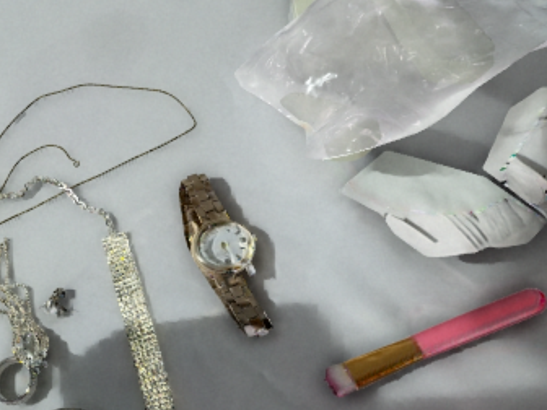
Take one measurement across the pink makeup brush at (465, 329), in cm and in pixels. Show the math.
True span ≈ 11.6 cm
Endpoints: (328, 384), (546, 298)
Span in pixels = sqrt((546 - 328)^2 + (384 - 298)^2) = 234 px
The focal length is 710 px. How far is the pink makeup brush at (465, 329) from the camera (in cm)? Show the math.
Distance = focal length * true span / span in pixels = 710 * 11.6 / 234 = 35.2 cm
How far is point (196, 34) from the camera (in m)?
0.464
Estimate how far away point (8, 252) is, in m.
0.410
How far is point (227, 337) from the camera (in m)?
0.370
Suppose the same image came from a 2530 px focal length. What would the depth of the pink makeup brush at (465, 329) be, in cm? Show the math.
Distance = focal length * true span / span in pixels = 2530 * 11.6 / 234 = 125.4 cm
